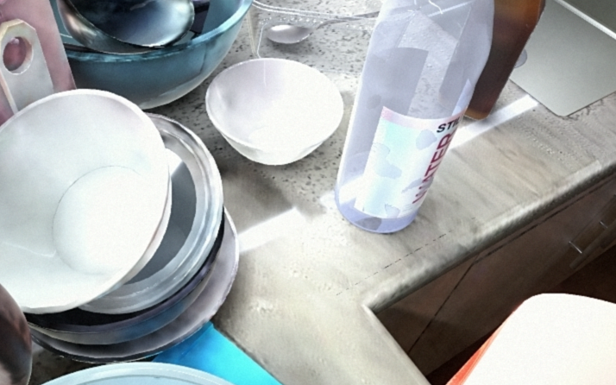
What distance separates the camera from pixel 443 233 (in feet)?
1.609

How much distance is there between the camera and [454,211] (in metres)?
0.510

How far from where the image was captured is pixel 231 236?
0.423m

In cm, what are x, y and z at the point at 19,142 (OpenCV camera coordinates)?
(-20.3, -3.5, 36.2)

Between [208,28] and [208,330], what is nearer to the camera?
[208,330]

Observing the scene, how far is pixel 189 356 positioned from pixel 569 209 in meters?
0.545

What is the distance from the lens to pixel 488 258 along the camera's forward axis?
2.072 ft

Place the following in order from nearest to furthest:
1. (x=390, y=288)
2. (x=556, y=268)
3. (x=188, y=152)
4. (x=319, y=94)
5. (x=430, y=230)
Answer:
(x=188, y=152) → (x=390, y=288) → (x=430, y=230) → (x=319, y=94) → (x=556, y=268)

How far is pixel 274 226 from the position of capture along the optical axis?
474 mm

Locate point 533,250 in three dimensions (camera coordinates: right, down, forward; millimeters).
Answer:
(328, 86, 777)

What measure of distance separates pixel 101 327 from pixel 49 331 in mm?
33

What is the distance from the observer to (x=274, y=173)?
515mm

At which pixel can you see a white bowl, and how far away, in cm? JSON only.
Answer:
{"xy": [92, 173], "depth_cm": 39.0}

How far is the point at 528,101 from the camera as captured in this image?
0.631m

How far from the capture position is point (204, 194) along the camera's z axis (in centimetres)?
37.1

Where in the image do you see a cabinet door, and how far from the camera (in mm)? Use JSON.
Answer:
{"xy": [447, 331], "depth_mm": 870}

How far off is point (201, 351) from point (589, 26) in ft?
3.315

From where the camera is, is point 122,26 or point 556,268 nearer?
point 122,26

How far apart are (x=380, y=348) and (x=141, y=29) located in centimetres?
34.2

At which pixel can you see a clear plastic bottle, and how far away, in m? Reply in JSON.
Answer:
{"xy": [443, 3], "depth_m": 0.325}
